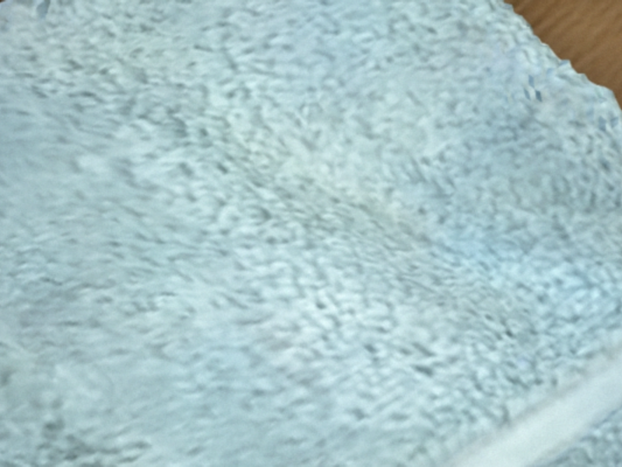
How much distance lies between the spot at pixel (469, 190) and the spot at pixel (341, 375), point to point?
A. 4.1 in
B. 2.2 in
B. 2.2 in
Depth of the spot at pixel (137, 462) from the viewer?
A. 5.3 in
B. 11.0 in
B. 11.0 in
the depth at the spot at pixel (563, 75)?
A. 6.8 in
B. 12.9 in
B. 12.9 in
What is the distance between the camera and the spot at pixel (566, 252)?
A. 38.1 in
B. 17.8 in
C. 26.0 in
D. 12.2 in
D. 12.2 in
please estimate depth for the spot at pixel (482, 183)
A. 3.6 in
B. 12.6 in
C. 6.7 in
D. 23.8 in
B. 12.6 in
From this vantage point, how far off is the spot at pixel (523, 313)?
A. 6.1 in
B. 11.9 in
B. 11.9 in
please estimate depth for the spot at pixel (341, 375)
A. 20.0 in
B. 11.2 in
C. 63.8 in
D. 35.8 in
B. 11.2 in
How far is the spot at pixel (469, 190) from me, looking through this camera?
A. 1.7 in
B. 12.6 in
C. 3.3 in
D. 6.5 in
B. 12.6 in
